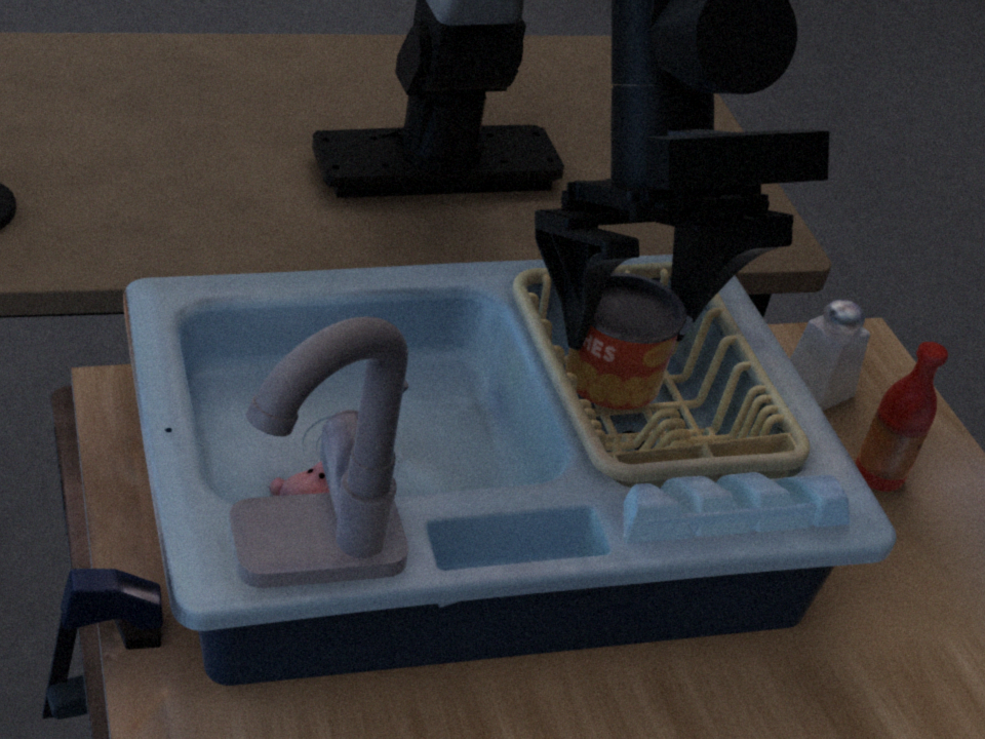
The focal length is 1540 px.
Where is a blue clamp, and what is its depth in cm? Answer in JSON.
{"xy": [91, 606], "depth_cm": 80.3}
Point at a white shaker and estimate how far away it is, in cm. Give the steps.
Position in the image: (832, 361)
Edges: (797, 345), (862, 362)
Size in the image = √((862 - 797)² + (362 - 345)²) = 67 px
Physical size ≈ 4.4 cm
Distance from the camera = focal length × physical size / size in the image = 1540 × 4.4 / 67 = 101.1 cm
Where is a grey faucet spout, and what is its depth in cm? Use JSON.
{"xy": [278, 414], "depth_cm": 65.0}
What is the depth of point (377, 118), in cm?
132.5
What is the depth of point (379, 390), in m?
0.700
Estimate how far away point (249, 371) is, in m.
0.967
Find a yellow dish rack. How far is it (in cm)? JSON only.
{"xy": [730, 452], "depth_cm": 87.9}
